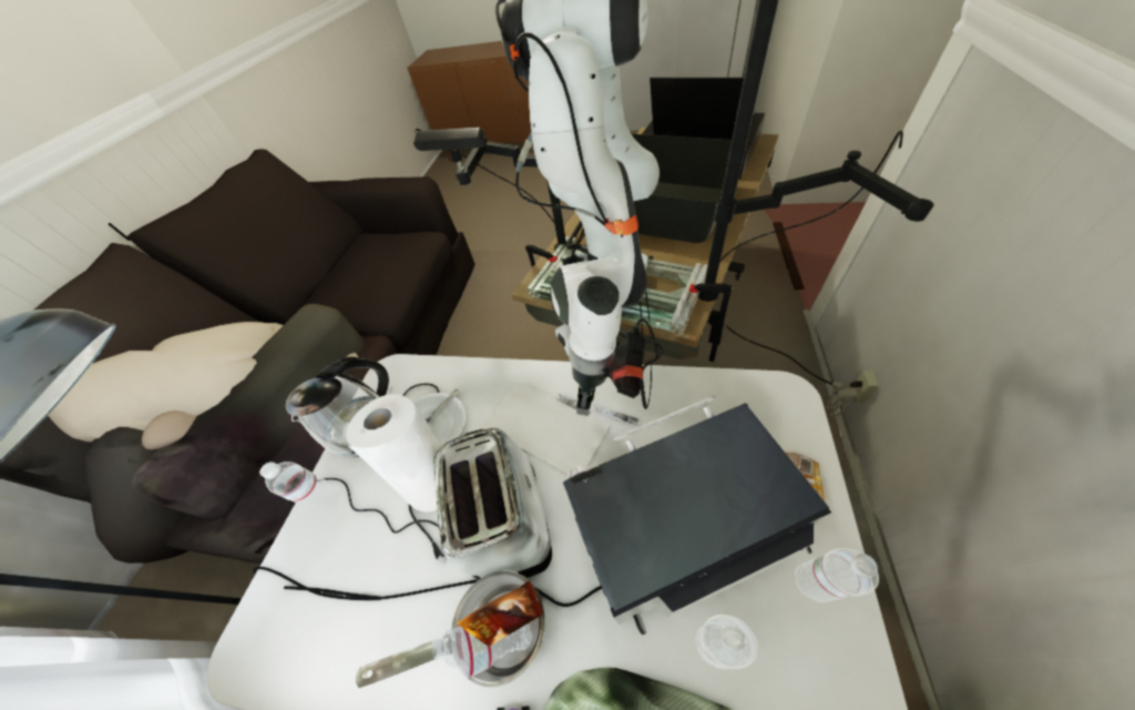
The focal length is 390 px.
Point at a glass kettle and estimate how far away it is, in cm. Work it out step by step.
Position in the image: (340, 395)
Edge pixels: (315, 439), (358, 358)
Apparent size = sqrt((358 - 315)^2 + (439 - 358)^2) = 92 px
Actual size ≈ 19.9 cm
Depth = focal length * actual size / apparent size = 390 * 19.9 / 92 = 84.4 cm
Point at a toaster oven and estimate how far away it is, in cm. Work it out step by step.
Position in the image: (665, 492)
Edge pixels: (592, 559), (792, 460)
Apparent size = sqrt((792 - 592)^2 + (559 - 460)^2) = 223 px
Actual size ≈ 35.1 cm
Depth = focal length * actual size / apparent size = 390 * 35.1 / 223 = 61.4 cm
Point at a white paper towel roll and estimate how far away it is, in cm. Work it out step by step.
Position in the image: (391, 448)
Edge pixels: (381, 476), (429, 428)
Apparent size = sqrt((429 - 381)^2 + (476 - 428)^2) = 68 px
Actual size ≈ 11.9 cm
Depth = focal length * actual size / apparent size = 390 * 11.9 / 68 = 68.2 cm
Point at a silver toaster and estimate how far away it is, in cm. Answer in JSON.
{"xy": [482, 524], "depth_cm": 64.6}
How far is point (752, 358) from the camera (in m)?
1.85
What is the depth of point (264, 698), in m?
0.69
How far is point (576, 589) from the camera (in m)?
0.72
